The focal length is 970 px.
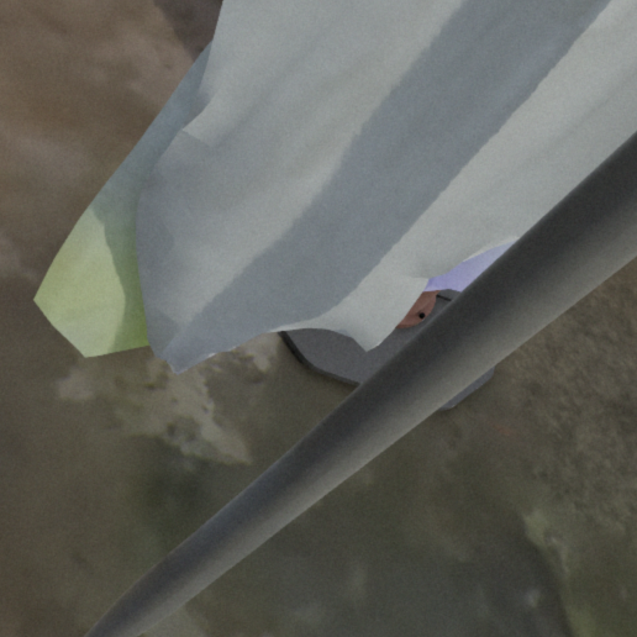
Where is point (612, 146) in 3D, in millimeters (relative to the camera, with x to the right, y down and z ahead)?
(116, -68, 380)

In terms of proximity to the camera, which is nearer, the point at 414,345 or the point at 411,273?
the point at 414,345

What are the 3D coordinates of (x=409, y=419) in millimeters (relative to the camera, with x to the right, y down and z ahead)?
(40, 45, 431)

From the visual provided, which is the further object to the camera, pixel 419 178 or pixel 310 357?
pixel 310 357

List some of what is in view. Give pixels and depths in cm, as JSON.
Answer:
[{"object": "metal drying rail", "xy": [540, 288], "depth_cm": 35.1}]

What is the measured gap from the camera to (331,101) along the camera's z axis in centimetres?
37.8

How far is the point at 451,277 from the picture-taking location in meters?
0.55

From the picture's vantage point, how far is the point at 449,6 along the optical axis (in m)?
0.34

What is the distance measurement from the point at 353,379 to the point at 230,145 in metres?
1.21

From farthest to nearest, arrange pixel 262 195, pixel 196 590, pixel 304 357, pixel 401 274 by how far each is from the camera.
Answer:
pixel 304 357 > pixel 196 590 > pixel 401 274 > pixel 262 195

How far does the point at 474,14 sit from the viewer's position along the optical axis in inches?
13.38

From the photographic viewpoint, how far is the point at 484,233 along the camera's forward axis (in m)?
0.43

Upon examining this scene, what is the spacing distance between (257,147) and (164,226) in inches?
3.42

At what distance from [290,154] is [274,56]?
0.04m

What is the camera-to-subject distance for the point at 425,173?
400mm

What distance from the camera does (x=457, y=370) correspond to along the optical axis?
39.7 cm

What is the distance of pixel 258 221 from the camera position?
1.445 ft

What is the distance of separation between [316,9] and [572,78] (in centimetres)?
10.0
